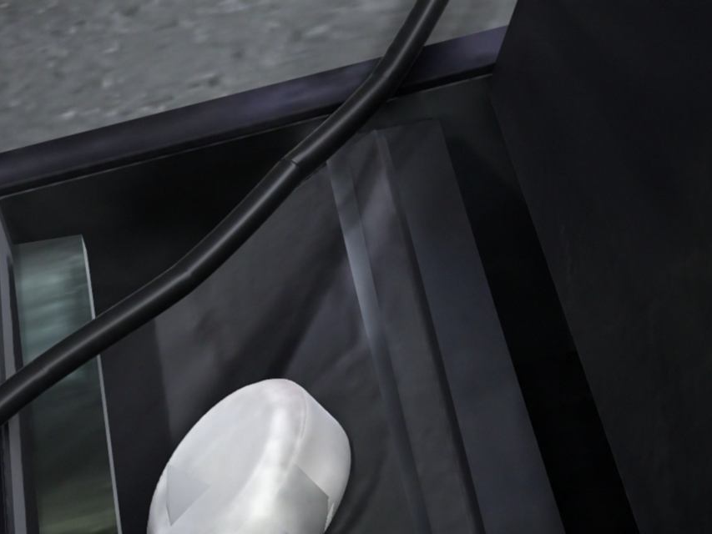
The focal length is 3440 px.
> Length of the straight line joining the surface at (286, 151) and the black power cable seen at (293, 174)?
~37 mm
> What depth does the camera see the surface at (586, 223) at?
~618 mm
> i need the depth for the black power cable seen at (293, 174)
~657 mm
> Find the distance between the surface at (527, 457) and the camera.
~590 mm
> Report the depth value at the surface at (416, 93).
~690 mm
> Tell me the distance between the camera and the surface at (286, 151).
~693 mm
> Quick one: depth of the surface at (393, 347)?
~626 mm
